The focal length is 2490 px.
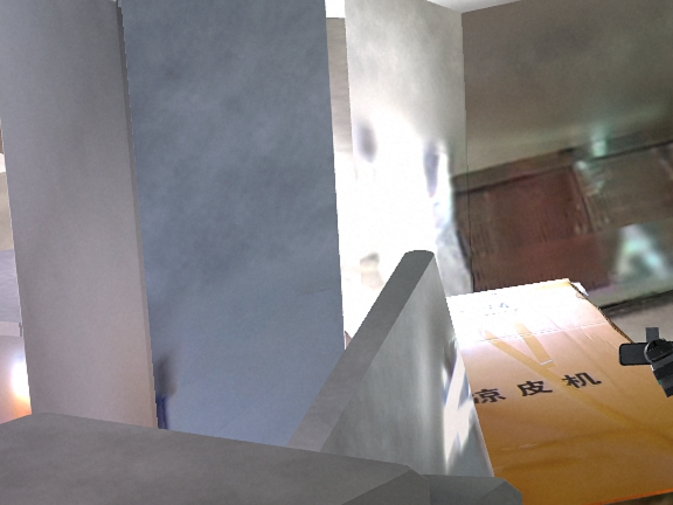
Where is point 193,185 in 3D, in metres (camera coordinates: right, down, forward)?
(-0.272, -0.128, 4.724)

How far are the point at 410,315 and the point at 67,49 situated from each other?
974 millimetres

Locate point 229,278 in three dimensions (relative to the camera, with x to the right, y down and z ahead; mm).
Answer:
(-207, 51, 4829)

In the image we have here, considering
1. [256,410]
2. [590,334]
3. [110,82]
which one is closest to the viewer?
[110,82]

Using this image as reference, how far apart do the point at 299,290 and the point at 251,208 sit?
0.218 m

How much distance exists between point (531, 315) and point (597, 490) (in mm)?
922

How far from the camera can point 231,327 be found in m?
4.863

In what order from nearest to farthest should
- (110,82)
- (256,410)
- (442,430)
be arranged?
(442,430) < (110,82) < (256,410)

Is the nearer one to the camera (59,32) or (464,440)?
(464,440)

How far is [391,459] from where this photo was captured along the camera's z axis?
4.003 m

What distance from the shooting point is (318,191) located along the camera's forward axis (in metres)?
4.893

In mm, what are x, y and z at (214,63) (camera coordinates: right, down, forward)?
(-230, -355, 4678)

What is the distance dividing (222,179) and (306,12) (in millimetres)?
359

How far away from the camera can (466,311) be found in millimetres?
5706

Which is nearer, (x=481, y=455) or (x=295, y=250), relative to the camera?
(x=481, y=455)

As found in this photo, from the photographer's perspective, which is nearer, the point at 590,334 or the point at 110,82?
the point at 110,82

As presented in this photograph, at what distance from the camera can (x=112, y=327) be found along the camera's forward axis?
489.3cm

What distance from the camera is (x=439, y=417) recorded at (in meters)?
4.298

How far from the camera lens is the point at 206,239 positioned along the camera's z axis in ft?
15.661

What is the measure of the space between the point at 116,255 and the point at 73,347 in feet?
1.214

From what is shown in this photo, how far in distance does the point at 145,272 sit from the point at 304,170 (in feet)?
1.270

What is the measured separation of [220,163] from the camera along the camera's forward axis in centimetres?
474.5

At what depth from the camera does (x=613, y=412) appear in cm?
513.9
